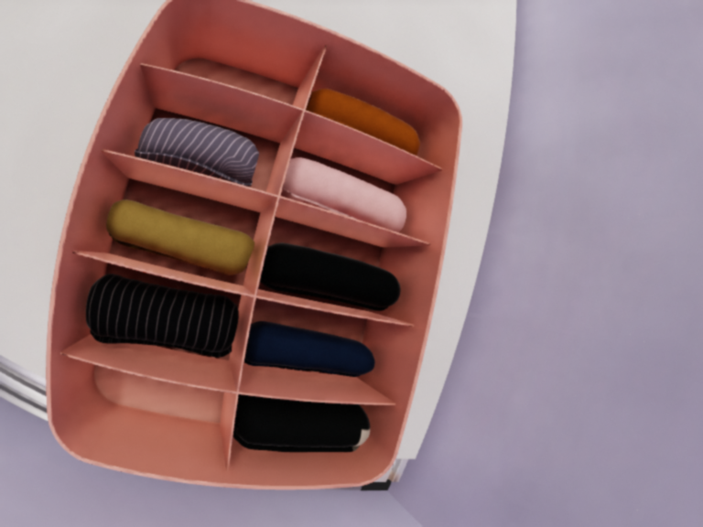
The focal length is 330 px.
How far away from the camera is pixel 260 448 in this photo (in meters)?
0.19

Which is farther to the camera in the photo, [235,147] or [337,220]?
[337,220]

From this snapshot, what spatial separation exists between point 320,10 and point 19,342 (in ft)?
1.35

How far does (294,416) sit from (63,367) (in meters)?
0.15

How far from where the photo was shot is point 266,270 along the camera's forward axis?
0.20 metres

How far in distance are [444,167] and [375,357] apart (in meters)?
0.16

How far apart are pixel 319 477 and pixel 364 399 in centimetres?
6.6

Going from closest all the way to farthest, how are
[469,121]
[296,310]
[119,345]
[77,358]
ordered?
[77,358], [119,345], [296,310], [469,121]

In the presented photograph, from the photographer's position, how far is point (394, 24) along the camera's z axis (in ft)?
0.99

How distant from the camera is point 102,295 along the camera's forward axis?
0.510 feet

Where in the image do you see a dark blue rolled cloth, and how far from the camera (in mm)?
[333, 353], 232 mm

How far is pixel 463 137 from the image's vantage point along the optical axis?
33.9cm

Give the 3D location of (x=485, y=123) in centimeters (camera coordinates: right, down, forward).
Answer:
(16.4, -17.1, 35.5)

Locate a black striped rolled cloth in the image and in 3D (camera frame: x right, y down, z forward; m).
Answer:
(142, 303), at (-0.124, 0.024, 0.167)

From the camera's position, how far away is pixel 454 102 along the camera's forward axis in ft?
0.75

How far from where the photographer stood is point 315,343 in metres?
0.23

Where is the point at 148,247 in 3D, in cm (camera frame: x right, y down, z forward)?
(-13.1, -1.0, 18.5)

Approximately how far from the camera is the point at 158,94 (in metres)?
0.18

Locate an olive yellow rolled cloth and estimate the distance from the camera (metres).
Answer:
(230,251), 0.198 metres

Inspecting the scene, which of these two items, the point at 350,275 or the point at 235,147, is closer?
the point at 235,147
